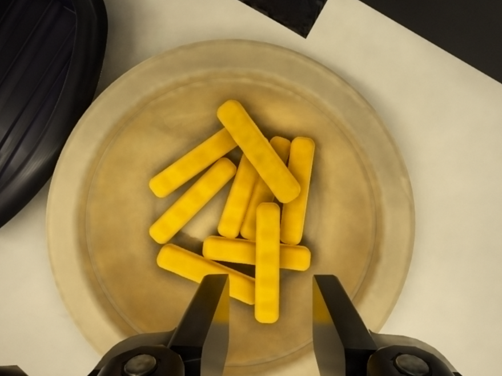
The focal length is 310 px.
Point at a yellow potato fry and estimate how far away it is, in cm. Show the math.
Location: (266, 277)
Endpoints: (266, 322), (268, 202)
Size in pixels = sqrt((268 - 266)^2 + (322 - 202)^2) = 120 px
True size: about 5.5 cm
Depth = focal length * true size / size in pixels = 310 * 5.5 / 120 = 14.2 cm
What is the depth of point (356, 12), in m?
0.170
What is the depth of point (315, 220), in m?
0.167
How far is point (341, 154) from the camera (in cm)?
14.6
